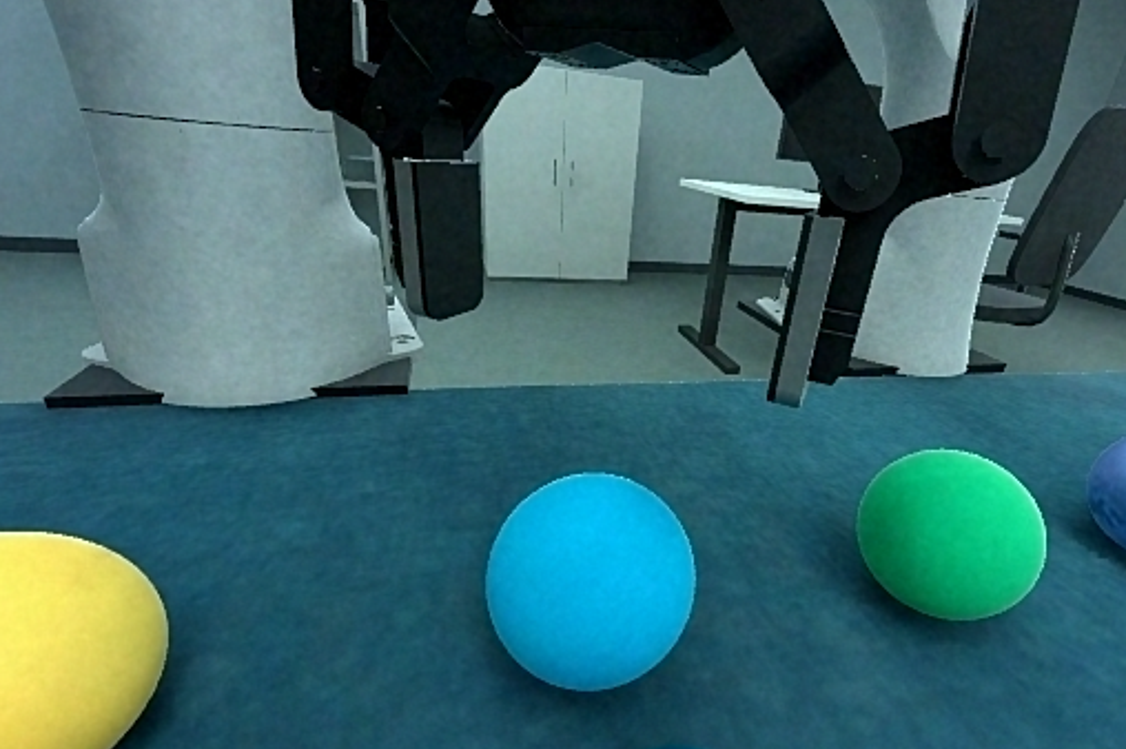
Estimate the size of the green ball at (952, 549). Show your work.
True size ≈ 6.0 cm
Opposite edges: (952, 450), (952, 619)
Apparent size = 619 − 450 = 169 px
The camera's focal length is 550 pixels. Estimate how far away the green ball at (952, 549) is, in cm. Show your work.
Distance = focal length × true size / apparent size = 550 × 6.0 / 169 = 19.5 cm
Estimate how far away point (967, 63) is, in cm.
7.9
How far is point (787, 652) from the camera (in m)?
0.190
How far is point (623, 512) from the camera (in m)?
0.152
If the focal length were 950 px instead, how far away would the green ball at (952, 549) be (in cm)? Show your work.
Distance = focal length × true size / apparent size = 950 × 6.0 / 169 = 33.7 cm
